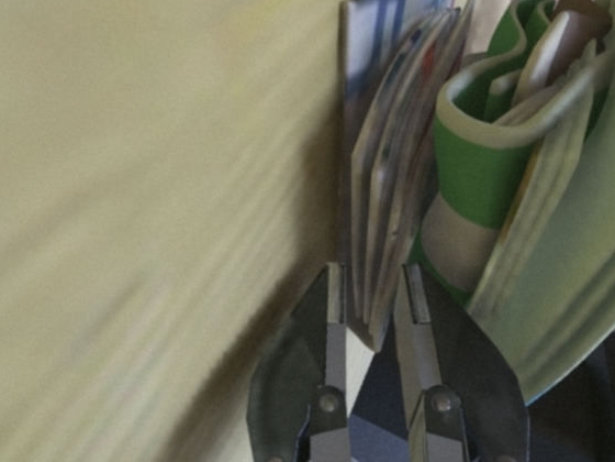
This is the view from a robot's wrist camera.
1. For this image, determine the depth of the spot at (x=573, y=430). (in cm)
40.8
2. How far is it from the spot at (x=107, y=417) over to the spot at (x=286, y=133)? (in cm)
6.5
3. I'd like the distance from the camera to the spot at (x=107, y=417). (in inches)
2.5
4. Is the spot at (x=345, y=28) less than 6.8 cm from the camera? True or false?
false
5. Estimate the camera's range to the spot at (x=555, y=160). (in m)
0.071
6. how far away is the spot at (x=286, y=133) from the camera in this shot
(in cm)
8.5
